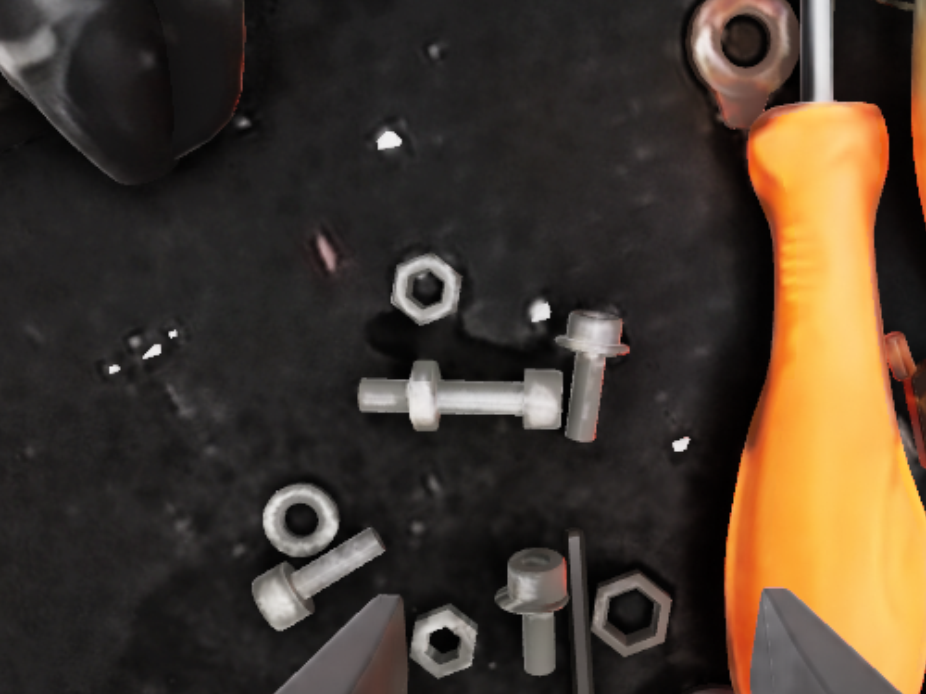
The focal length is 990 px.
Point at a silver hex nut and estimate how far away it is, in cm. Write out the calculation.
Location: (452, 285)
Edge pixels: (396, 265), (455, 312)
Apparent size = sqrt((455 - 396)**2 + (312 - 265)**2) = 75 px
Actual size ~ 1.2 cm
Depth = focal length * actual size / apparent size = 990 * 1.2 / 75 = 15.8 cm
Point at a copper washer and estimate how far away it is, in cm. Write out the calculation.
Location: (743, 95)
Edge pixels: (692, 16), (783, 81)
Apparent size = sqrt((783 - 692)**2 + (81 - 16)**2) = 112 px
Actual size ~ 1.8 cm
Depth = focal length * actual size / apparent size = 990 * 1.8 / 112 = 15.9 cm
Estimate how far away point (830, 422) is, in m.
0.151
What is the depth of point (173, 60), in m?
0.142
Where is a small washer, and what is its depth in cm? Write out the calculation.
Location: (321, 535)
Edge pixels: (263, 520), (338, 520)
Apparent size = 338 - 263 = 75 px
Actual size ~ 1.2 cm
Depth = focal length * actual size / apparent size = 990 * 1.2 / 75 = 15.8 cm
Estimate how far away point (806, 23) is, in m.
0.158
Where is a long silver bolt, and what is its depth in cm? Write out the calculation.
Location: (482, 396)
Edge pixels: (357, 396), (560, 396)
Apparent size = 560 - 357 = 203 px
Actual size ~ 3.3 cm
Depth = focal length * actual size / apparent size = 990 * 3.3 / 203 = 16.1 cm
